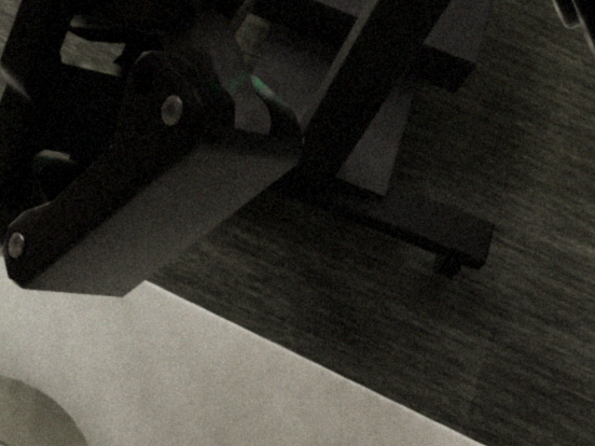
The range from the camera to the surface at (288, 218) is 1.91 m.
From the lens, the surface at (176, 246) is about 0.24 m away.
For the surface at (359, 125) versus the surface at (301, 293), the deeper object is the surface at (301, 293).
Measured point to point, the surface at (237, 250) and the surface at (36, 380) are 1.56 m apart.
As the crow flies, the surface at (1, 396) to the surface at (176, 246) is 0.06 m.
From the viewpoint of this photo, the surface at (1, 396) is 0.27 m away.
